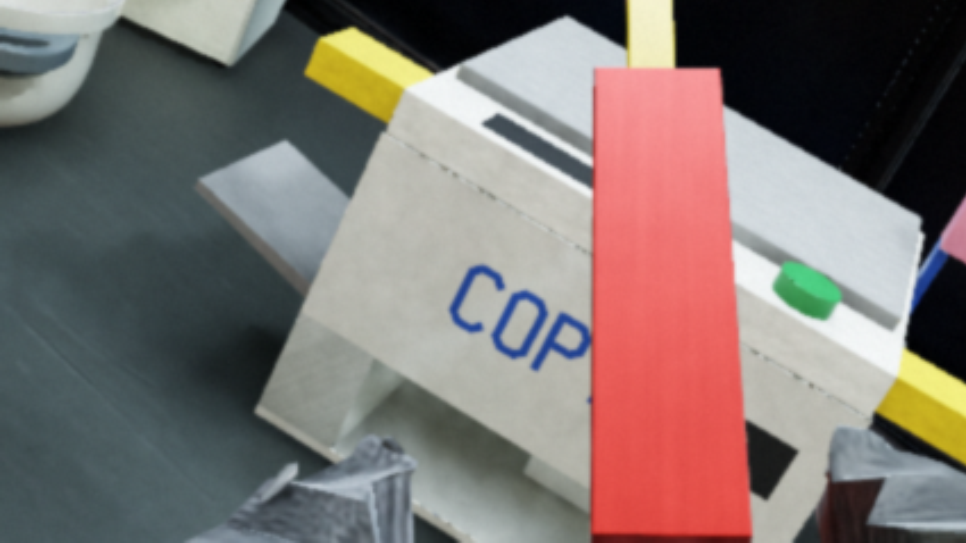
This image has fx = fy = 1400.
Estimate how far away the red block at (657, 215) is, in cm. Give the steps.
Physical span ≈ 1.5 cm
Edges: (593, 215), (729, 215)
Span in pixels = 729 − 593 = 136 px
Distance from the camera = focal length × physical span / span in pixels = 1400 × 1.5 / 136 = 15.4 cm
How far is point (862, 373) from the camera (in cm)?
40.4
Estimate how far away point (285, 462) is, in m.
0.454
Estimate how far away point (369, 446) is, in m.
0.134
